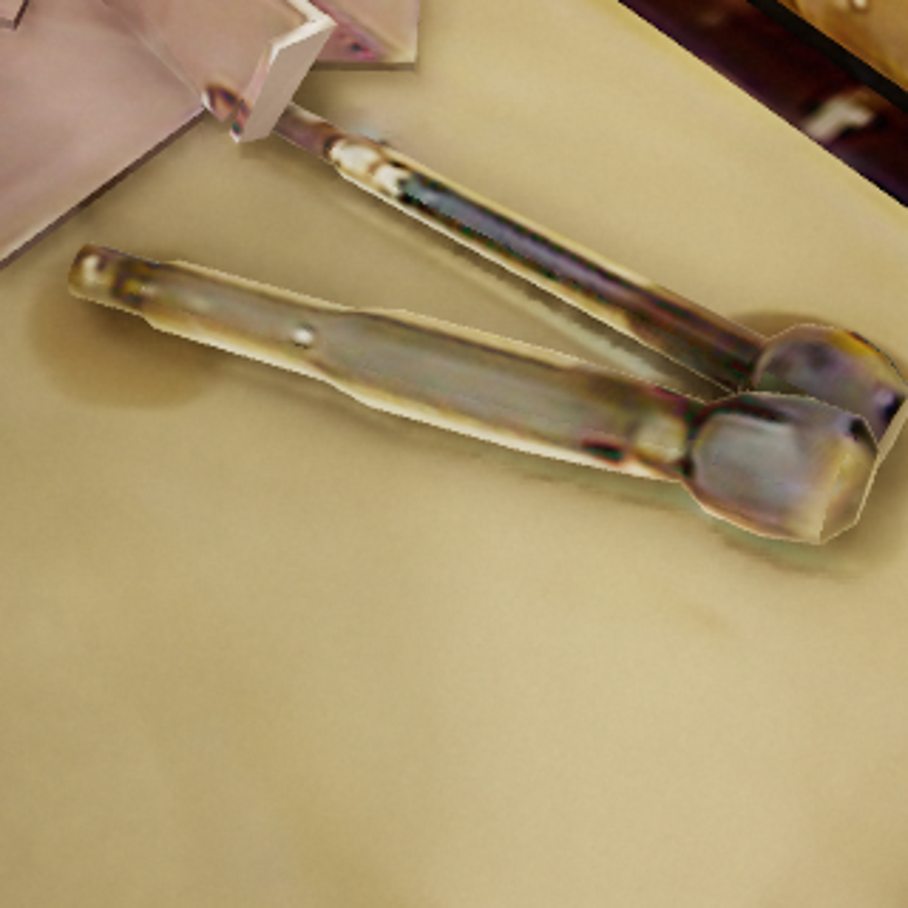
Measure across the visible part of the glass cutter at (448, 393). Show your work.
Physical size ≈ 13.6 cm
Edge pixels: (162, 331), (870, 485)
Size in the image = √((870 - 162)² + (485 - 331)²) = 725 px
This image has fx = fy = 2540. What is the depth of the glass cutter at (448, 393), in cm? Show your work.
Distance = focal length × physical size / size in the image = 2540 × 13.6 / 725 = 47.6 cm
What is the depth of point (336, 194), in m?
0.503
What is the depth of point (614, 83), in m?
0.528
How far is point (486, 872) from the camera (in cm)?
42.1
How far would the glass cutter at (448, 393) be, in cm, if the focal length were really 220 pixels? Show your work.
Distance = focal length × physical size / size in the image = 220 × 13.6 / 725 = 4.1 cm
